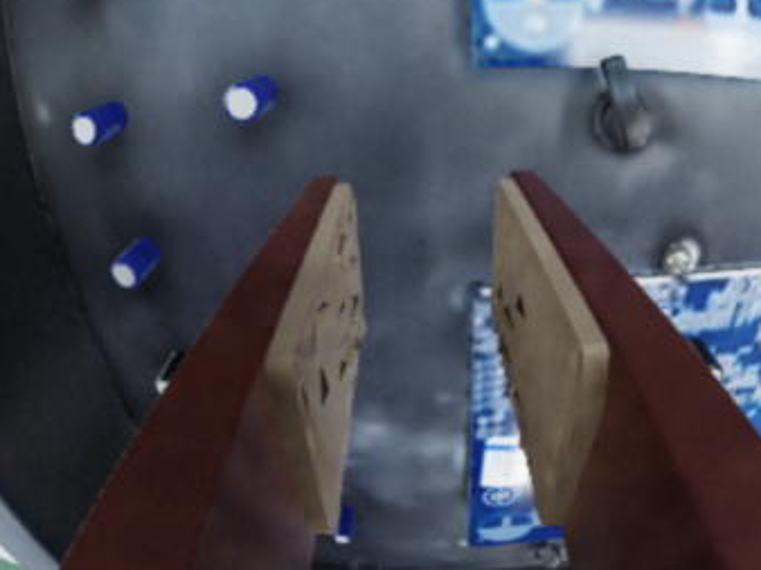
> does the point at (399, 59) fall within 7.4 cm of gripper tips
yes
